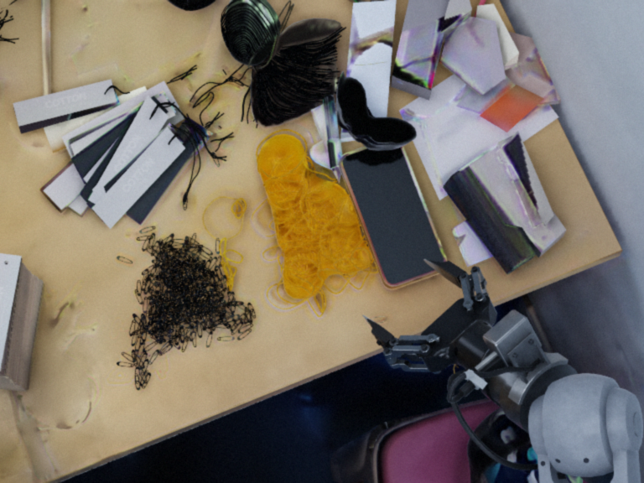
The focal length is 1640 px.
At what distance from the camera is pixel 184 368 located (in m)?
1.858

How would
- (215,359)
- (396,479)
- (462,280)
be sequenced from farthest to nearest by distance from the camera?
(396,479) → (215,359) → (462,280)

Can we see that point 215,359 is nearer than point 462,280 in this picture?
No

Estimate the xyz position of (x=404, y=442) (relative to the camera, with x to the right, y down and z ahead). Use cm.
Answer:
(10.6, 25.9, 210.5)

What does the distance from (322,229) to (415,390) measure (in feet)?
2.519

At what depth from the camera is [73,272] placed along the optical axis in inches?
74.39

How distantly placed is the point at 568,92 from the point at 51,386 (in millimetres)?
681

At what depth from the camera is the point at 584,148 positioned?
6.291 ft

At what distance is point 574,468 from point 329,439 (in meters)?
1.129

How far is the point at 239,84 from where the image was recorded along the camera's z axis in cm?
194.9

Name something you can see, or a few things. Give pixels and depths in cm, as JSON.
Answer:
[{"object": "black phone", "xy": [408, 236], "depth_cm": 188.1}]

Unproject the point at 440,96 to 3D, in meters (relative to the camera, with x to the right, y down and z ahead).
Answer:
(0.141, -0.173, 1.944)

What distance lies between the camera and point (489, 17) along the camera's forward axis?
193.9 cm

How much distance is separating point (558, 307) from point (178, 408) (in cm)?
73.7

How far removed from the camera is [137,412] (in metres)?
1.845

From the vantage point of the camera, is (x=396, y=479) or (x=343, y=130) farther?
(x=396, y=479)

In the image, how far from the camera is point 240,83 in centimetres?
195.1

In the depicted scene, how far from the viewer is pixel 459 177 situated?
1895mm
